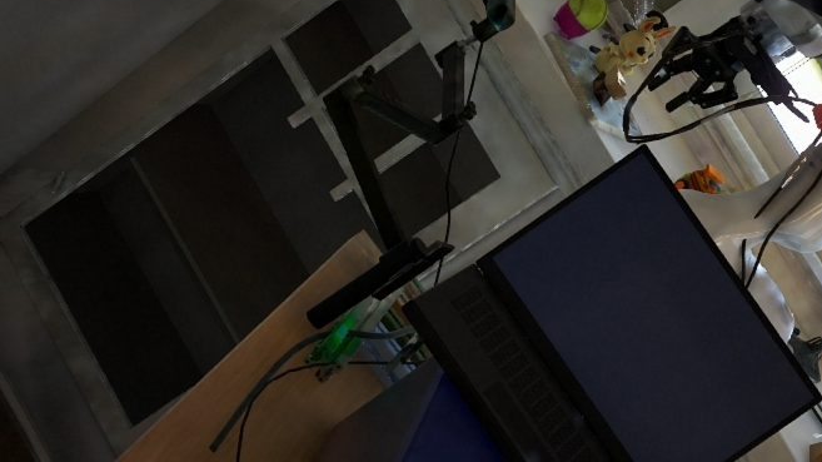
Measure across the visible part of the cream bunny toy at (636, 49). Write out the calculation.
Physical size ≈ 5.5 cm
Edges: (624, 33), (646, 62)
Size in the image = √((646 − 624)² + (62 − 33)²) = 36 px
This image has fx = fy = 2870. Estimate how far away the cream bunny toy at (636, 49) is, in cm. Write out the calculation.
Distance = focal length × physical size ÷ size in the image = 2870 × 5.5 ÷ 36 = 438.5 cm
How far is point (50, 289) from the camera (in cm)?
459.2
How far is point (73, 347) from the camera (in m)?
4.575
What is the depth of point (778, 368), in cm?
337.5
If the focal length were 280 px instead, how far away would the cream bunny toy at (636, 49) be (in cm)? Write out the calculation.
Distance = focal length × physical size ÷ size in the image = 280 × 5.5 ÷ 36 = 42.8 cm
